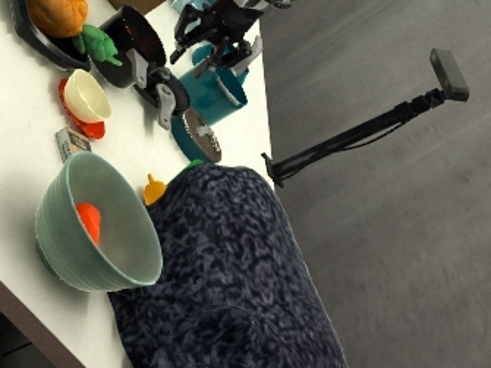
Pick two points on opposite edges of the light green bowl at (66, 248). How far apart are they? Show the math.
Actual size: about 14.2 cm
Edges: (60, 170), (120, 290)
Apparent size = sqrt((120 - 60)^2 + (290 - 170)^2) = 134 px
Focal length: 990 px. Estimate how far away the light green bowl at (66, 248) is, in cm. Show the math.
Depth = focal length * actual size / apparent size = 990 * 14.2 / 134 = 104.9 cm
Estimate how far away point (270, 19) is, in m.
3.215
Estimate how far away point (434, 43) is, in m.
2.501
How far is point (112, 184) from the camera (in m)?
1.164
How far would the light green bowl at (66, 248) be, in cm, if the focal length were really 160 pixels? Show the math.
Depth = focal length * actual size / apparent size = 160 * 14.2 / 134 = 17.0 cm
